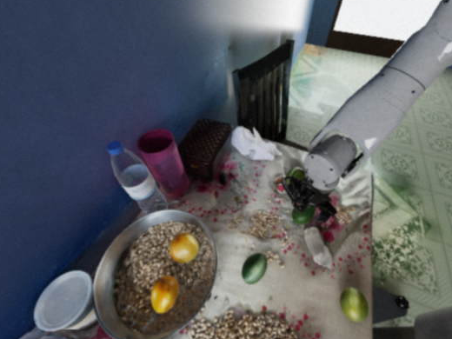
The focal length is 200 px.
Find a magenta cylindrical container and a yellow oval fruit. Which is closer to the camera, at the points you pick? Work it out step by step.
Magenta cylindrical container: at (169, 176), depth ≈ 64.6 cm
Yellow oval fruit: at (187, 243), depth ≈ 52.4 cm
Depths: 52.4 < 64.6
Closer to the camera: yellow oval fruit
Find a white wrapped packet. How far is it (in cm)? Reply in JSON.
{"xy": [316, 250], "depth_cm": 61.1}
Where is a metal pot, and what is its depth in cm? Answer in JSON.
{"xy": [121, 242], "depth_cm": 54.9}
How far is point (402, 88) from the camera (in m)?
0.35
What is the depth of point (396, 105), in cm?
35.6
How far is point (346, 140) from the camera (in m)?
0.44
